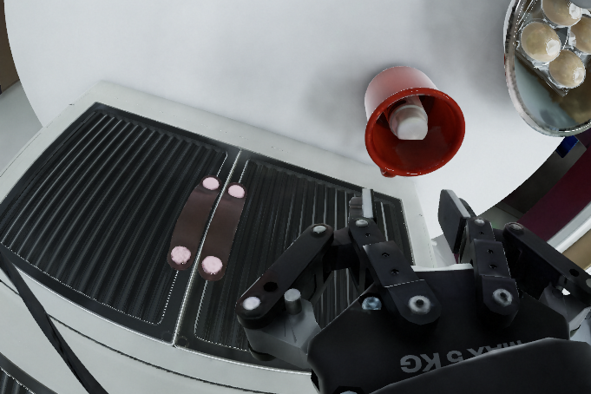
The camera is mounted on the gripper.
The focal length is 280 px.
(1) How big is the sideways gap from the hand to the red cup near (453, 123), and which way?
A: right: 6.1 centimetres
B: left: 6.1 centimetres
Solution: A
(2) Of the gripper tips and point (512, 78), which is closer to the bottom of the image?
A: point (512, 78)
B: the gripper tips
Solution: B
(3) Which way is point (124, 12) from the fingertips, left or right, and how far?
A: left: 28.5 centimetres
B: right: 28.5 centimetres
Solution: A
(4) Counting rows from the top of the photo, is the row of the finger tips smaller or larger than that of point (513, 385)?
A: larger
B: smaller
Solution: B
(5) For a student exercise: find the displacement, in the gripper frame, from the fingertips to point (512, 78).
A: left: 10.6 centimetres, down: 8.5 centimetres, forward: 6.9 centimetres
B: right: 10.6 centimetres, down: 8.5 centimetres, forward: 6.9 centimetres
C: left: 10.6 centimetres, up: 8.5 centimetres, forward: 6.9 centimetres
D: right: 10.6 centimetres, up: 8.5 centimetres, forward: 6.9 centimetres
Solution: D
